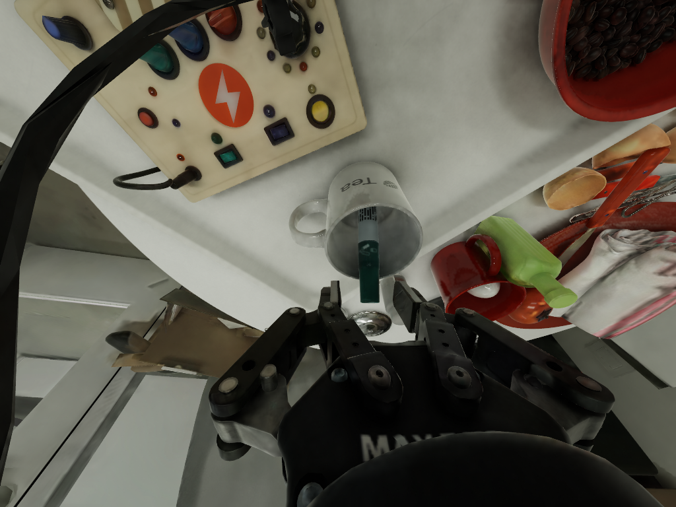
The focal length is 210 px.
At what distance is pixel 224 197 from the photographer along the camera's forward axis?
254 millimetres

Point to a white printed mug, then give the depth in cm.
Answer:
(395,244), 21.7 cm

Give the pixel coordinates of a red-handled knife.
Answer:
[637, 173]

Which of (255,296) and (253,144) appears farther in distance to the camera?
(255,296)

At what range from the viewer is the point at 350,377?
2.87 inches

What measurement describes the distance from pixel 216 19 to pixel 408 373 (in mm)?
216

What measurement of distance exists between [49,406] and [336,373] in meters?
1.334

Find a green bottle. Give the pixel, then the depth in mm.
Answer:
[537, 270], 208 mm

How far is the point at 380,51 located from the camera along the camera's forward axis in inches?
6.72

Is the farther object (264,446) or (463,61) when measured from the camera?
(463,61)

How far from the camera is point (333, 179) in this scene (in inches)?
9.40

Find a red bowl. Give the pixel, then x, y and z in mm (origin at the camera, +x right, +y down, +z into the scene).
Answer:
(647,91), at (228, -119, 155)

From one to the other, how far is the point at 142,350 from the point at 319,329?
0.790m

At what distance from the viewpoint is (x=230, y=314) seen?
0.421 meters

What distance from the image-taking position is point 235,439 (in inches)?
2.74

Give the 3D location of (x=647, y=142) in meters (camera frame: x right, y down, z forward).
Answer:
(0.265, -0.095, 0.181)

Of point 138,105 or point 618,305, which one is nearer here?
point 138,105

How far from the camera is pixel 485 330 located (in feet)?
0.334

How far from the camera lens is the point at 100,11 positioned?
137 mm

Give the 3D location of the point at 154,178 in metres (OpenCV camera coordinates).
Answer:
(-0.208, -0.085, 0.240)

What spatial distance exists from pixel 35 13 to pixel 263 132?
0.495 feet

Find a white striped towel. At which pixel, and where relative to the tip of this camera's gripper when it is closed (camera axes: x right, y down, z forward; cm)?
(593,311), offset (34.7, 5.5, 13.6)
